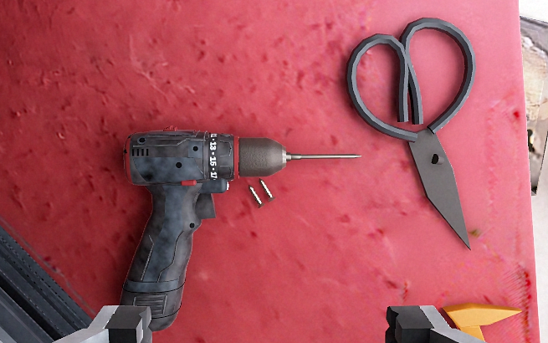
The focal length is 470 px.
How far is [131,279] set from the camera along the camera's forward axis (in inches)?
16.50

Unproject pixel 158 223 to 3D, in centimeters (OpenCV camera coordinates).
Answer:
(-10.2, 4.6, 41.4)

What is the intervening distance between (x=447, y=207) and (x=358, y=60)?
0.17m

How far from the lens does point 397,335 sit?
0.14 meters

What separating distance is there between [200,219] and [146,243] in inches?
2.01

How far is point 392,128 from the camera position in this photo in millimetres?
437

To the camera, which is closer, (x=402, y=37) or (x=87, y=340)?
(x=87, y=340)

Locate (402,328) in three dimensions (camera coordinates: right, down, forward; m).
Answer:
(0.038, 0.046, 0.139)

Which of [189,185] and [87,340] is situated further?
[189,185]

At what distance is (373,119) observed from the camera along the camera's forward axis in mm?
435

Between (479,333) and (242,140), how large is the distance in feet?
1.00

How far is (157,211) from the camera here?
0.41 meters

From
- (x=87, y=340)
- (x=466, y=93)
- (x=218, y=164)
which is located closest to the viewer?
(x=87, y=340)

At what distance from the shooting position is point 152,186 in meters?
0.41

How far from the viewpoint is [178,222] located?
0.41 meters

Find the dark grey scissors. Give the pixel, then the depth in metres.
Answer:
(446, 204), 0.458 metres

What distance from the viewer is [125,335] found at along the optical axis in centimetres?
13.8
